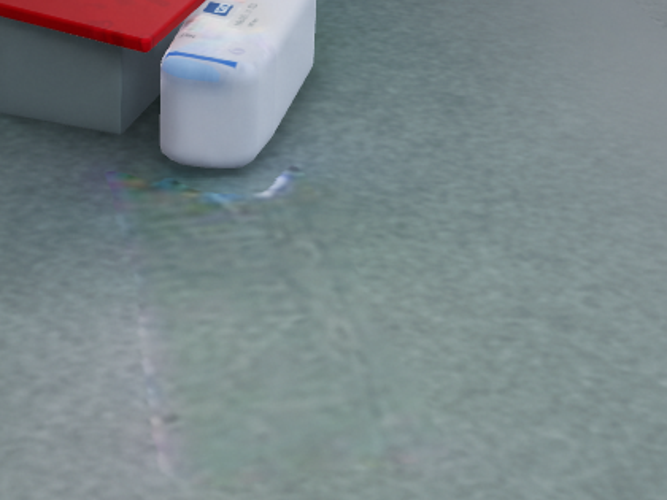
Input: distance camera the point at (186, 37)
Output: 1.68 meters
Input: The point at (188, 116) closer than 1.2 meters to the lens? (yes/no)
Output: no
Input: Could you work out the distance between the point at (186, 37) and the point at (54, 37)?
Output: 0.11 meters
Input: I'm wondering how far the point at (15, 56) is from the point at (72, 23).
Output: 0.08 meters
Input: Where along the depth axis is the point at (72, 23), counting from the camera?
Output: 1.66 meters
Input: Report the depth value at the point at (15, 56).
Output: 1.72 meters
